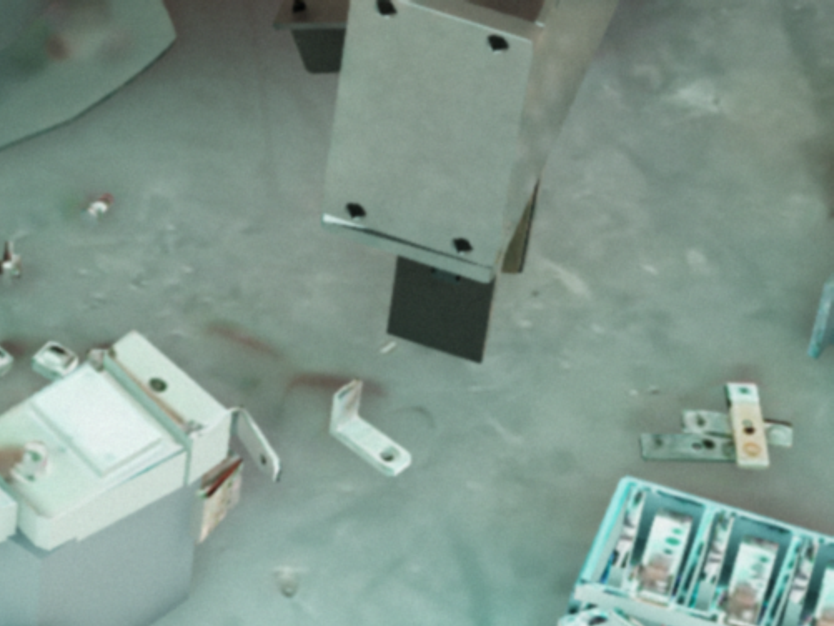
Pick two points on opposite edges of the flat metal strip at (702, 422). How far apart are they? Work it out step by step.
Physical size ≈ 1.3 cm
Edges: (681, 421), (730, 425)
Apparent size = √((730 - 681)² + (425 - 421)²) = 49 px
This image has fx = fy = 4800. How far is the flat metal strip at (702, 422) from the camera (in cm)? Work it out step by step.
Distance from the camera = focal length · physical size / apparent size = 4800 · 1.3 / 49 = 127.3 cm
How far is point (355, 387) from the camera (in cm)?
126.1
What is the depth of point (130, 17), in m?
1.36
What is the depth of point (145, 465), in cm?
116.5
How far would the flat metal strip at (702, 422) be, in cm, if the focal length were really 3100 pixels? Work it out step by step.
Distance from the camera = focal length · physical size / apparent size = 3100 · 1.3 / 49 = 82.2 cm
